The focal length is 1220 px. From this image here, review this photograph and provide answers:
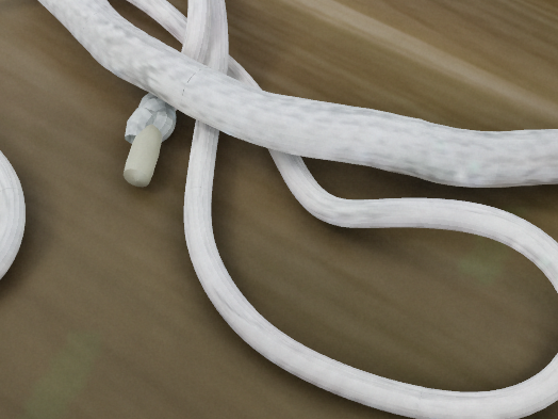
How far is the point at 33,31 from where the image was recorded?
0.331 meters

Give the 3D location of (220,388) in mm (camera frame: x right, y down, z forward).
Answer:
(-11, 35, 237)

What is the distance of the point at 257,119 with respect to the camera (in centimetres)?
27.1

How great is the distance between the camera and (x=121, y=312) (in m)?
0.252

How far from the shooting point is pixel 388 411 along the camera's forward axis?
0.231m

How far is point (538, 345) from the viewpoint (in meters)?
0.248

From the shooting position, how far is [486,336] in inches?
9.83

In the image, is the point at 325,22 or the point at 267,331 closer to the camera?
the point at 267,331

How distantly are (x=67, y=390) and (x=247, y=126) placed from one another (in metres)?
0.073

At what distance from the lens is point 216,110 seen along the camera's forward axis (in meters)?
0.275

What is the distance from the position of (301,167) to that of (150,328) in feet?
0.184

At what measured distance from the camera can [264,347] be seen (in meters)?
0.239

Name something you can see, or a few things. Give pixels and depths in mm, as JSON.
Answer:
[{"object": "white strings", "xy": [219, 287], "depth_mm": 249}]

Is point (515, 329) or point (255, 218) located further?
point (255, 218)

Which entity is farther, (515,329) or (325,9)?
(325,9)

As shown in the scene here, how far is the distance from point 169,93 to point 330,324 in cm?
6.9

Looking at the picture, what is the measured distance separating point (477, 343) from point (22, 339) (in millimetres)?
92

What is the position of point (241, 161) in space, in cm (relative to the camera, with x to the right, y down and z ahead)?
(-0.9, -1.1, 29.1)
